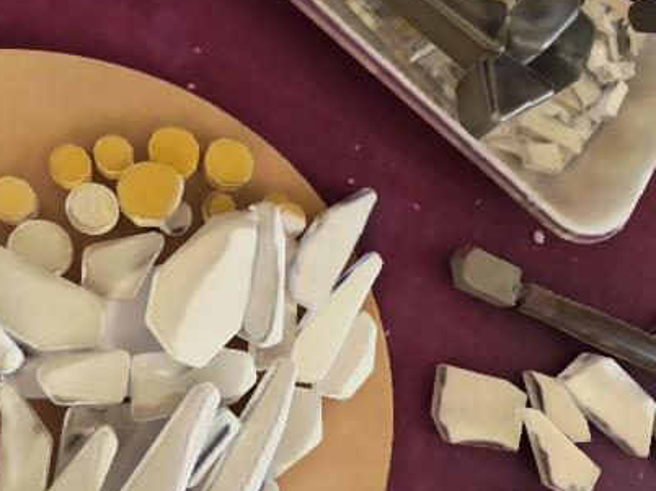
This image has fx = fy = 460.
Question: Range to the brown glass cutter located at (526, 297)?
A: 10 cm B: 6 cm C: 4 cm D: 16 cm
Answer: D

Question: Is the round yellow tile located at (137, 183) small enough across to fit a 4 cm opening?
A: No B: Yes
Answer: B

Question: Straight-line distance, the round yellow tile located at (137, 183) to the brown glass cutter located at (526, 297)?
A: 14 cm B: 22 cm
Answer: A

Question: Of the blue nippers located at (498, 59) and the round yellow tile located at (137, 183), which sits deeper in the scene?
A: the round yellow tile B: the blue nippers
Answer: B

